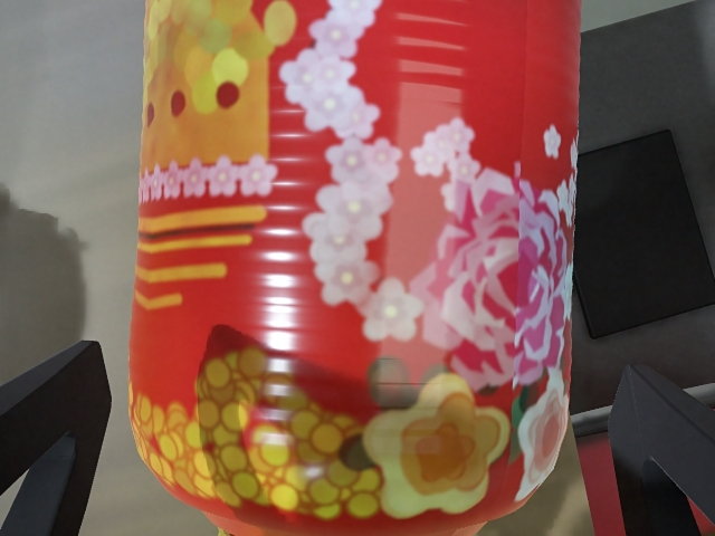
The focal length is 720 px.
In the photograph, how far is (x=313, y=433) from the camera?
13.2 centimetres

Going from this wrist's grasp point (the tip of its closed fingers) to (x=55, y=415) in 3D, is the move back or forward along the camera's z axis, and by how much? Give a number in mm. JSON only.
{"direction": "back", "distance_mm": 20}

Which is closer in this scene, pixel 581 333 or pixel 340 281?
pixel 340 281

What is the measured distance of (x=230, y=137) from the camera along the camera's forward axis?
0.139 metres

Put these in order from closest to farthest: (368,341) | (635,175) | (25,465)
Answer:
(25,465) → (368,341) → (635,175)

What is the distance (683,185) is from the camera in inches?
31.06

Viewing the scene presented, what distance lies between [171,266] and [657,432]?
0.094 meters

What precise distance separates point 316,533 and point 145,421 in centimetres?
4.3

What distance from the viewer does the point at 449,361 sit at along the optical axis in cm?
13.5

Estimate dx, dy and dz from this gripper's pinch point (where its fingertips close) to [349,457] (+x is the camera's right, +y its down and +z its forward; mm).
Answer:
(-2, 16, 13)

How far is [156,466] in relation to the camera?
151 millimetres

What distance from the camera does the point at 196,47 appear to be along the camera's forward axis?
144mm

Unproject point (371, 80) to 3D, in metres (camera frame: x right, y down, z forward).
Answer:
(0.003, -0.034, 0.132)

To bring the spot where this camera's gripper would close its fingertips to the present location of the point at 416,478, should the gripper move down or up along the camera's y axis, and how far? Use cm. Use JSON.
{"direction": "down", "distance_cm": 2.1}

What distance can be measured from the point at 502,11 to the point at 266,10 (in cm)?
4.5

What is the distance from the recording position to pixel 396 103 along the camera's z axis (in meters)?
0.132

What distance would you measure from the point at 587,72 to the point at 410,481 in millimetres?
751

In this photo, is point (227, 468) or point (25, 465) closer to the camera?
point (25, 465)

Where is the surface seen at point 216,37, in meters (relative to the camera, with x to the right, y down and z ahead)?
(-0.028, -0.045, 0.141)

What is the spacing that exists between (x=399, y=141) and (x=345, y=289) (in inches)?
1.14

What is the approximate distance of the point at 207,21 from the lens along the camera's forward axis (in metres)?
0.143

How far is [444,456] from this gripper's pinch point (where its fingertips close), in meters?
0.028

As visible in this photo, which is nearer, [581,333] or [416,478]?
[416,478]

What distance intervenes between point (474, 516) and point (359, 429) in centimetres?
3.4

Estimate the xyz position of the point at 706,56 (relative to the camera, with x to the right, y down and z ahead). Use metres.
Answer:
(0.387, -0.235, 0.799)

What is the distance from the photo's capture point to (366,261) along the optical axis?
0.132 m

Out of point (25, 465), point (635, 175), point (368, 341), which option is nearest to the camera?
point (25, 465)
